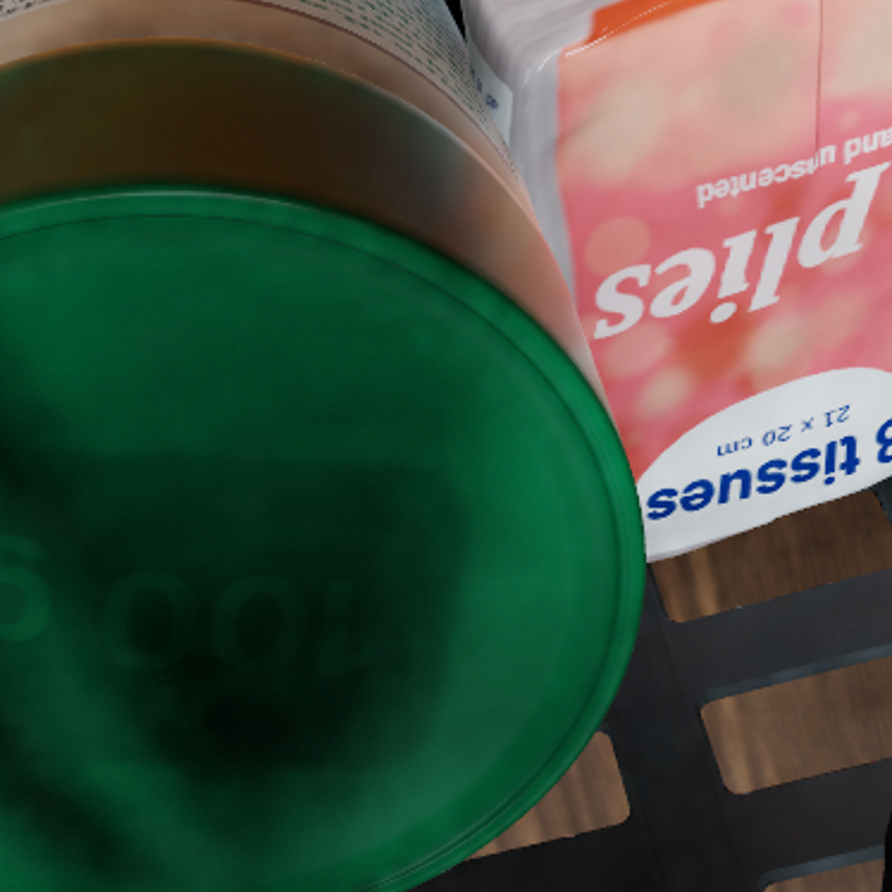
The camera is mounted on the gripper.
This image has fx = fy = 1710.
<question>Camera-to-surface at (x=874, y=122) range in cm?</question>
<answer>15.3cm</answer>
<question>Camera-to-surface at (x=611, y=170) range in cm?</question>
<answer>15.1cm</answer>
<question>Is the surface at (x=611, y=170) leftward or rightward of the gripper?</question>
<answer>right</answer>
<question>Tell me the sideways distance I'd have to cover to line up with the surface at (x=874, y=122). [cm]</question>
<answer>right by 6.1cm</answer>
